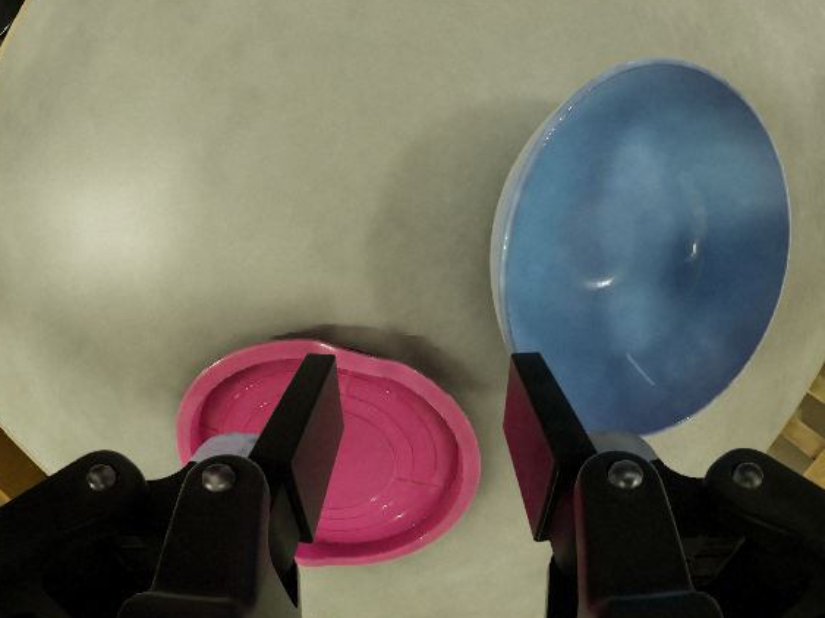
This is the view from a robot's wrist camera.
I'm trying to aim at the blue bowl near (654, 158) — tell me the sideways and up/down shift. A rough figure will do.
12 centimeters right, 6 centimeters up
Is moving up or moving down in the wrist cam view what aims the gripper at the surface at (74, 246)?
Up
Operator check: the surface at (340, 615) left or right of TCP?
Left
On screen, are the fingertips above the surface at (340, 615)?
Yes
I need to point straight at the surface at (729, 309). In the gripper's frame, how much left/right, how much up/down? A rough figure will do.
15 centimeters right, 1 centimeter down
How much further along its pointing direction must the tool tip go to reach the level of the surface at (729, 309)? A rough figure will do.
7 centimeters
